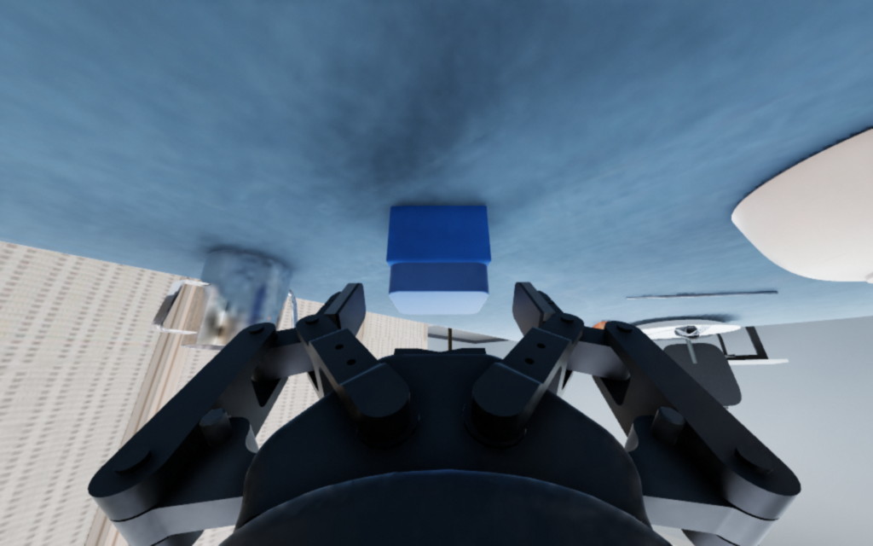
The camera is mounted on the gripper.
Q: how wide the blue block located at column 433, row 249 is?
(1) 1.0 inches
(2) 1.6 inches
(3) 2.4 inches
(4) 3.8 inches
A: 3
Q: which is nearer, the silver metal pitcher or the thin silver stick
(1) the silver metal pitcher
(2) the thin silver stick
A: 1
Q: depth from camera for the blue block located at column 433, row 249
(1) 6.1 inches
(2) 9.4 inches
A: 1
